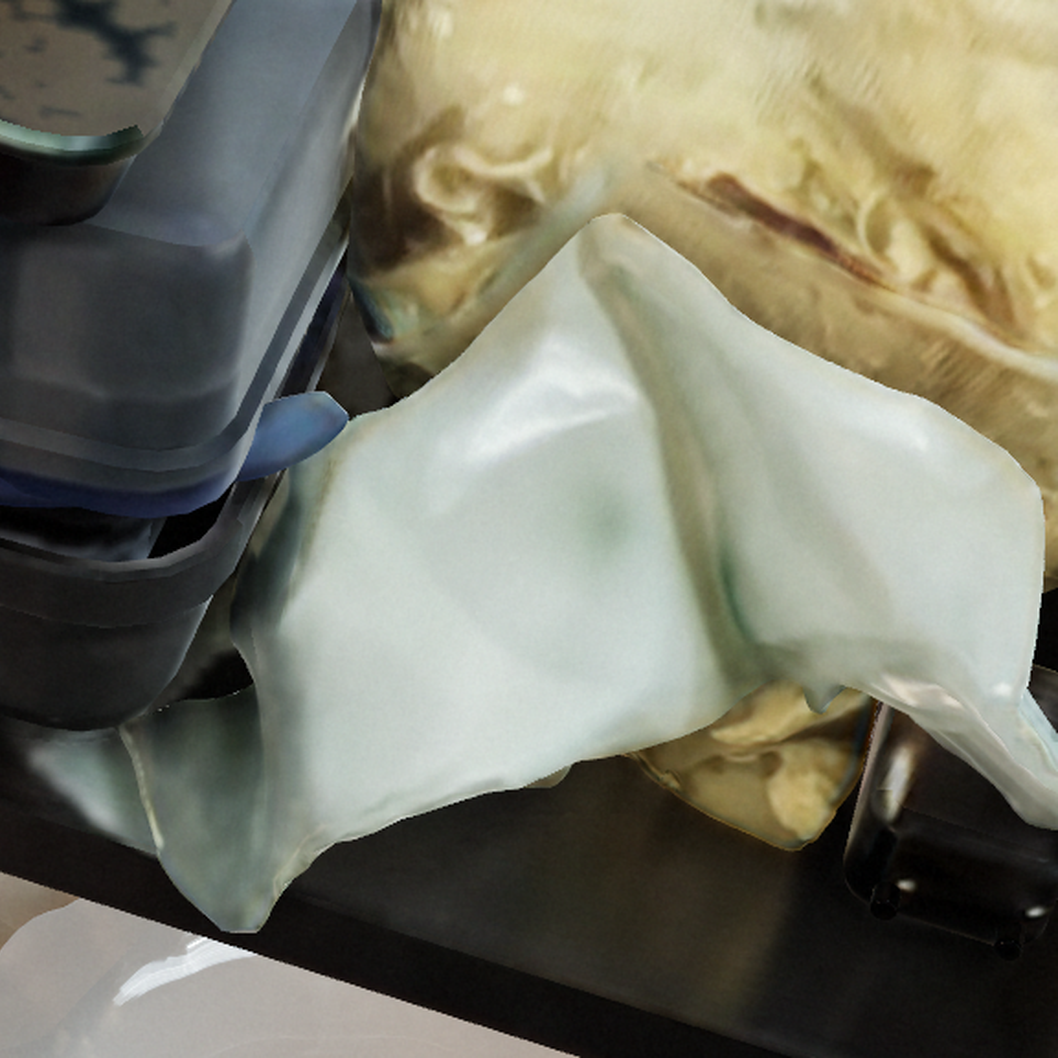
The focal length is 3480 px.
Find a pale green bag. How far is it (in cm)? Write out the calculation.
Pixel: (471, 632)
Opposite edges: (231, 599), (1041, 495)
Apparent size = sqrt((1041 - 231)^2 + (599 - 495)^2) = 817 px
Physical size ≈ 12.8 cm
Depth = focal length * physical size / apparent size = 3480 * 12.8 / 817 = 54.5 cm
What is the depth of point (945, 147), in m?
0.515
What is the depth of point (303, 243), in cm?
53.4
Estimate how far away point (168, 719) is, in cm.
55.7
